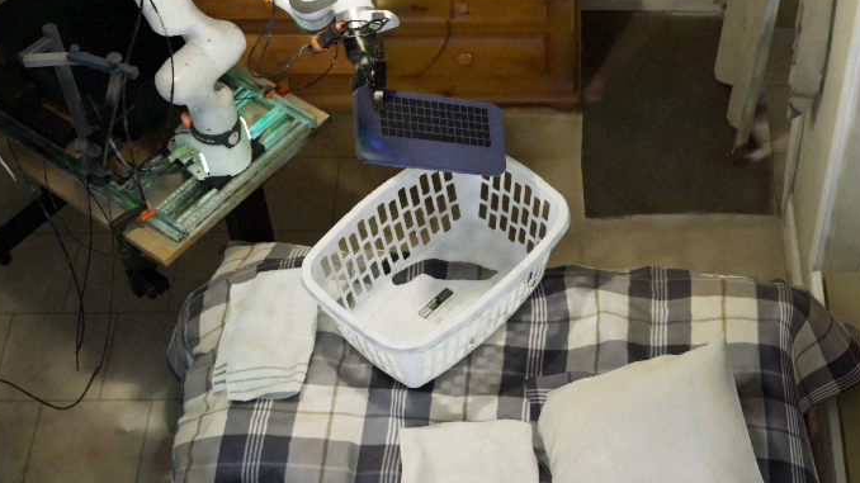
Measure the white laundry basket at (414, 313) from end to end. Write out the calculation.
True span ≈ 58.7 cm
Edges: (350, 342), (525, 167)
Span in the image = √((525 − 350)² + (342 − 167)²) = 247 px
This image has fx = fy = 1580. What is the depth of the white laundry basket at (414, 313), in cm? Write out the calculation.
Depth = focal length × true span ÷ span in the image = 1580 × 58.7 ÷ 247 = 375.5 cm
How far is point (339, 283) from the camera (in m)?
3.699
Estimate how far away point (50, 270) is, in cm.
475.0
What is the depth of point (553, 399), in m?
3.505
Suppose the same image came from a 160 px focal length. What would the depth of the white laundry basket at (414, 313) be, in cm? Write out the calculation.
Depth = focal length × true span ÷ span in the image = 160 × 58.7 ÷ 247 = 38.0 cm
